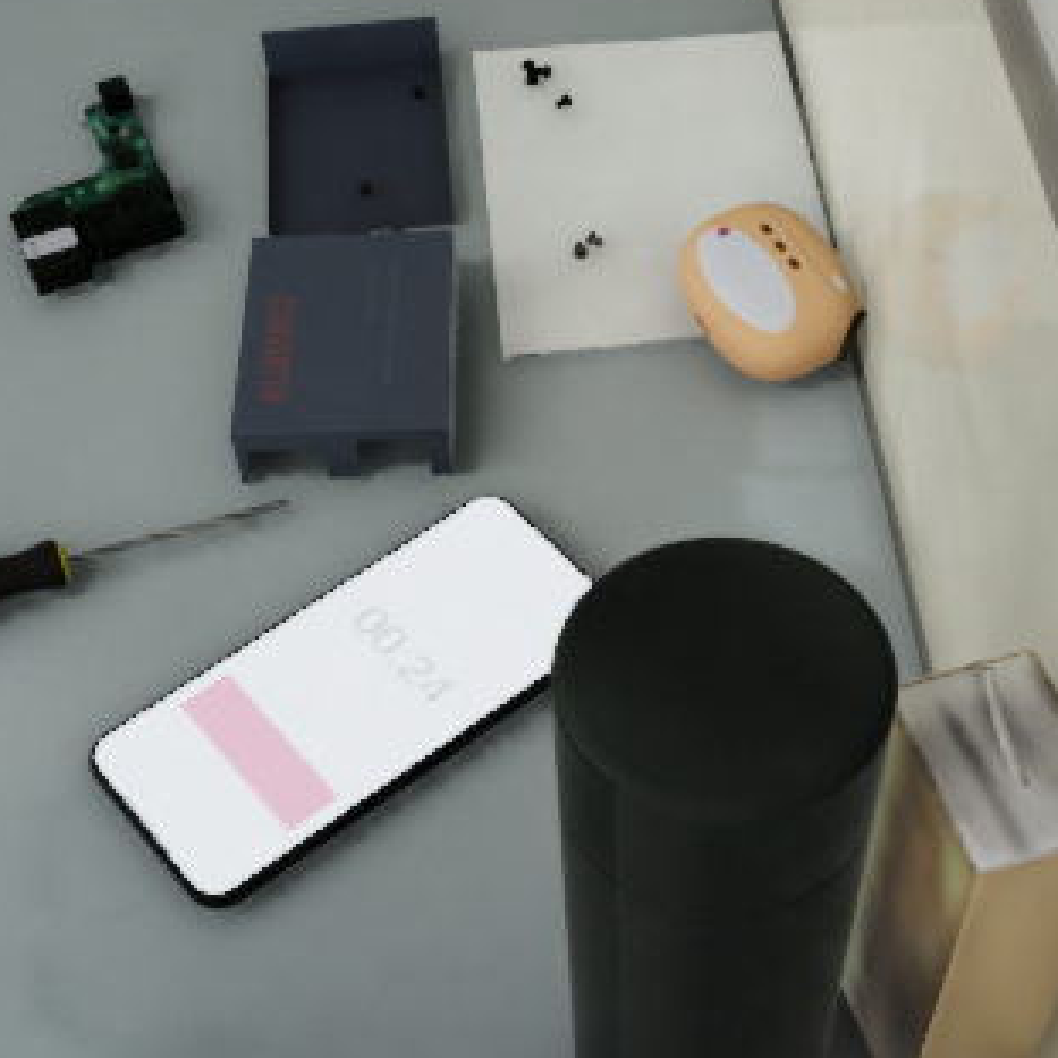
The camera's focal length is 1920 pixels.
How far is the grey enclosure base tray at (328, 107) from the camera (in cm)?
75.5
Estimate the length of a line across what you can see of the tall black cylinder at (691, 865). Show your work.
True size ≈ 6.3 cm
Edge pixels: (562, 865), (863, 865)
Apparent size = 863 - 562 = 301 px
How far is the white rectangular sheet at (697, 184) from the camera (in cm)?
73.4
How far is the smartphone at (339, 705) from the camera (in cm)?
61.4
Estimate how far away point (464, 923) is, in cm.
56.0
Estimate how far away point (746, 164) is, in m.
0.73
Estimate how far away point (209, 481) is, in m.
0.66
